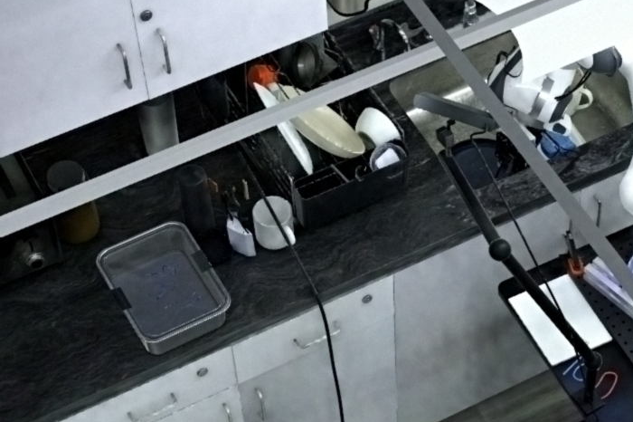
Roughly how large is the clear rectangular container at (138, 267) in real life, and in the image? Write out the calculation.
Actual span ≈ 26.6 cm
Edges: (136, 235), (196, 338)
Span in the image = sqrt((196 - 136)^2 + (338 - 235)^2) = 119 px
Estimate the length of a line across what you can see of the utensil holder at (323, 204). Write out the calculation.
Actual span ≈ 26.7 cm
Edges: (295, 207), (409, 159)
Span in the image = sqrt((409 - 295)^2 + (207 - 159)^2) = 124 px
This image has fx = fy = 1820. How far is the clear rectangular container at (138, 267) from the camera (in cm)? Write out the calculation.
Depth = focal length * actual span / span in the image = 1820 * 26.6 / 119 = 406.8 cm
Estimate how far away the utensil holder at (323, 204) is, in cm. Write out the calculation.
Depth = focal length * actual span / span in the image = 1820 * 26.7 / 124 = 391.9 cm
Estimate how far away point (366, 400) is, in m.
4.37
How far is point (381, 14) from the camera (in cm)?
428.7
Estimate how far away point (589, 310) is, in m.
4.05
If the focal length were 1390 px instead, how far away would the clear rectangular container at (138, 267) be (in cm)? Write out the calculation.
Depth = focal length * actual span / span in the image = 1390 * 26.6 / 119 = 310.7 cm
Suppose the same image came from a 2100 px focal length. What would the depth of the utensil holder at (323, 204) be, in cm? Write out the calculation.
Depth = focal length * actual span / span in the image = 2100 * 26.7 / 124 = 452.2 cm
